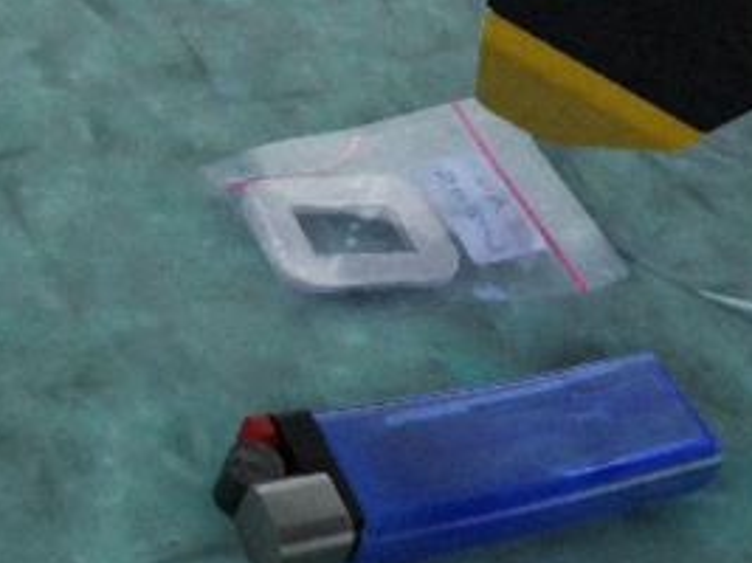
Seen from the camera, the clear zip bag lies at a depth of 0.29 m.
